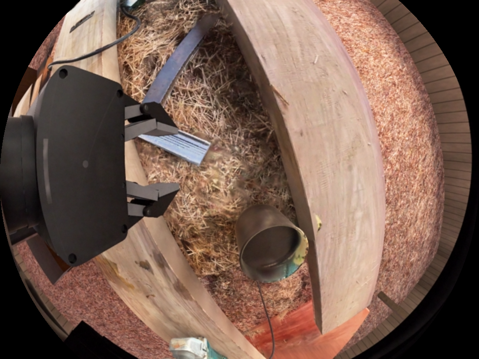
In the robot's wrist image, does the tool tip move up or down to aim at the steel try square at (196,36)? up
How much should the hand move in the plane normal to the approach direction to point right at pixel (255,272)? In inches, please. right: 3.6 and down: 6.4
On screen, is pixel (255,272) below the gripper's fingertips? yes
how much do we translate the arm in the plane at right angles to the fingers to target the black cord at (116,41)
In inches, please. left: 6.0 and up: 8.9
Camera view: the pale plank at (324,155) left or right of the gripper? right
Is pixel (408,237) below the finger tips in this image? yes
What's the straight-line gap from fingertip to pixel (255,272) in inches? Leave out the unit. 7.5
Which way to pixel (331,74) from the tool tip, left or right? right
